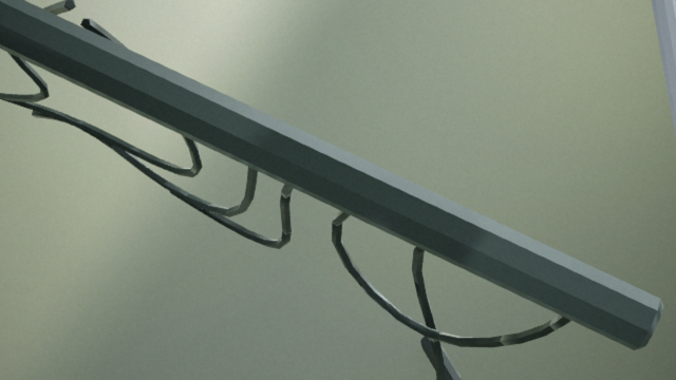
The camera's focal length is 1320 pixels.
Q: farther from camera: the spot at pixel <400, 321> than the spot at pixel <99, 131>?
A: No
Q: farther from camera: the spot at pixel <91, 30> than the spot at pixel <462, 343>?
A: No
Q: farther from camera: the spot at pixel <427, 324> than the spot at pixel <528, 333>?
A: Yes
